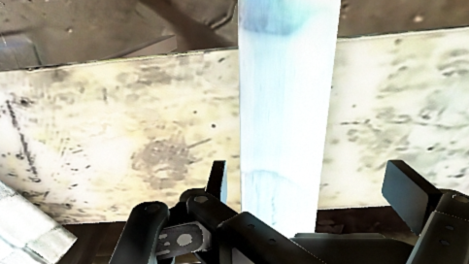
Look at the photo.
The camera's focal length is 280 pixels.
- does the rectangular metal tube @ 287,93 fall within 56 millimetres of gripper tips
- no
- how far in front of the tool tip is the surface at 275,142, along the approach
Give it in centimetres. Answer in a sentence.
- The remaining forward travel before the fingers are even with the surface at 275,142 is 8.2 centimetres.
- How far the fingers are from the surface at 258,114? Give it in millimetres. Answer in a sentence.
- Measured at the fingertips, my distance to the surface at 258,114 is 86 millimetres.
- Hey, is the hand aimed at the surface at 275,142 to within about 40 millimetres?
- yes
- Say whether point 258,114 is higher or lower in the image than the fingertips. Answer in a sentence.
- Point 258,114 is higher in the image.
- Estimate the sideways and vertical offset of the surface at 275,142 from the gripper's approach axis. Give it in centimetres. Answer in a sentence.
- The sideways and vertical offset from the gripper's axis to the surface at 275,142 is 0.6 centimetres left and 1.7 centimetres down.
